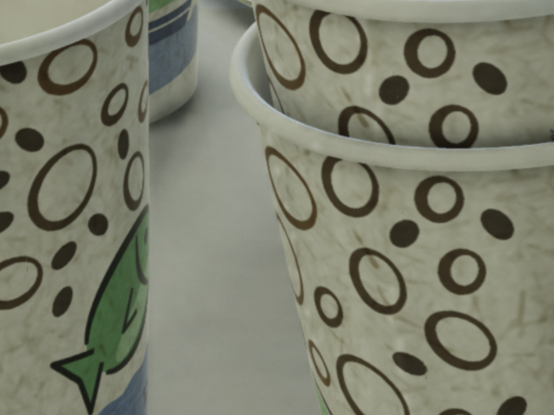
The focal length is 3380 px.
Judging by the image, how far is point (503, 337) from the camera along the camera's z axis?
1.758 ft

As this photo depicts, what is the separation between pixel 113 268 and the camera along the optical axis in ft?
2.006

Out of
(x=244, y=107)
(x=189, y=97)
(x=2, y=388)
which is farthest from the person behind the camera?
(x=189, y=97)

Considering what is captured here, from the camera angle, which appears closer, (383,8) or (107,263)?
(383,8)

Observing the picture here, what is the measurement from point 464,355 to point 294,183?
0.039 m

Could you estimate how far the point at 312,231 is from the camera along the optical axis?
545 millimetres

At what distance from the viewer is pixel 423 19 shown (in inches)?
19.97

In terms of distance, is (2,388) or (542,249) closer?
(542,249)

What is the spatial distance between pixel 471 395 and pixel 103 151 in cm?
9.2

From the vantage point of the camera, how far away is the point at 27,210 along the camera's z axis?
59.0cm

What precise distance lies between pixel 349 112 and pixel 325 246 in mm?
27

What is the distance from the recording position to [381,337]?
545 millimetres

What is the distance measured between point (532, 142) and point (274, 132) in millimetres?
43

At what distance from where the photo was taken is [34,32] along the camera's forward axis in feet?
2.134

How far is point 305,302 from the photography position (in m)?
0.560

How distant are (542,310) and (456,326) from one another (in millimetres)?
14

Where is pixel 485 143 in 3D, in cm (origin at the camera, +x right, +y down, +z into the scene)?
(3.2, -1.0, 52.0)

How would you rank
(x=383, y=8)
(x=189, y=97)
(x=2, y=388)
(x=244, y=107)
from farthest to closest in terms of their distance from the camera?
(x=189, y=97) → (x=2, y=388) → (x=244, y=107) → (x=383, y=8)

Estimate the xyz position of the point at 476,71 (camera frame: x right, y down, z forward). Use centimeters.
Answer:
(3.0, -2.1, 51.3)

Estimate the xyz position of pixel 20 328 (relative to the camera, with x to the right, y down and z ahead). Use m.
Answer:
(-0.046, 0.022, 0.601)

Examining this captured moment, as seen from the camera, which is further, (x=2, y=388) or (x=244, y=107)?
(x=2, y=388)

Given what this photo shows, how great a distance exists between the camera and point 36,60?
0.578 meters
